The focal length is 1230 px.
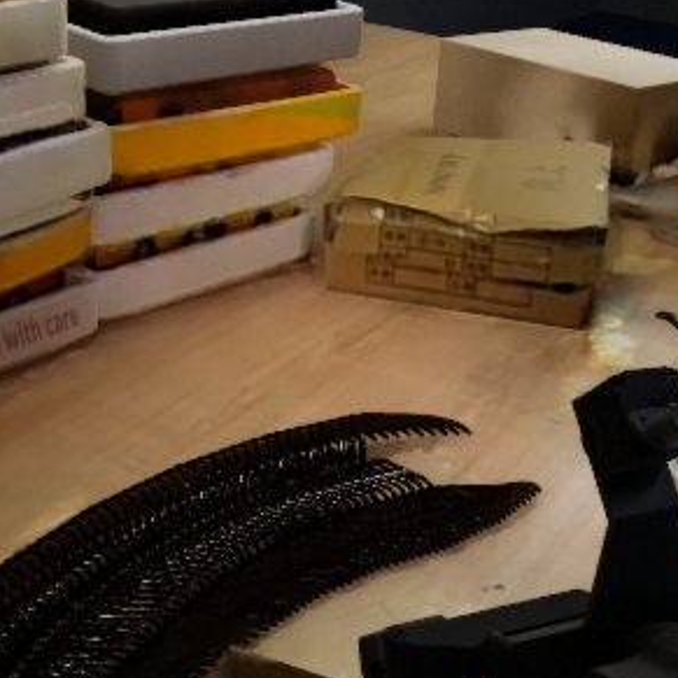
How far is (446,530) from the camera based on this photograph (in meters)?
0.99

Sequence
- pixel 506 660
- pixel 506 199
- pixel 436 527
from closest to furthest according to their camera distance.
pixel 506 660 → pixel 436 527 → pixel 506 199

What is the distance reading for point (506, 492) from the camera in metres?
1.04

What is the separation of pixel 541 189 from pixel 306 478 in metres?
0.68

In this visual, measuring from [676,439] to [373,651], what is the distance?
0.441ft

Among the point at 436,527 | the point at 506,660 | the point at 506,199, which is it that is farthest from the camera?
the point at 506,199

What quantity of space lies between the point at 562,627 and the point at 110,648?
501mm

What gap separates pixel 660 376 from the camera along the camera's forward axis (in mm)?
352

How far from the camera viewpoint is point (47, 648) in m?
0.79

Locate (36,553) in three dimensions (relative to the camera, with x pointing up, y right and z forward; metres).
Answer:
(-0.155, -0.219, 0.895)

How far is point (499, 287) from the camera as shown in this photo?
4.688ft

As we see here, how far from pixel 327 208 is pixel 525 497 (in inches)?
20.20

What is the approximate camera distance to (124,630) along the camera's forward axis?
80.9 centimetres

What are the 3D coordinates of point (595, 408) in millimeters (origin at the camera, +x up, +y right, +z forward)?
(-20, 75, 355)

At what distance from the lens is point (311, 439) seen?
3.581 feet

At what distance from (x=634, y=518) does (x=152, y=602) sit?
543mm

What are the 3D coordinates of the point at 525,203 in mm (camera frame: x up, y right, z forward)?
(164, 226, 1485)

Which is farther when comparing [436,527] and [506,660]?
[436,527]

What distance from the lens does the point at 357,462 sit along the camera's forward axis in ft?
3.37

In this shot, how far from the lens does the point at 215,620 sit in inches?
33.53

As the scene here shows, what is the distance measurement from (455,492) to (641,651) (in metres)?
0.68
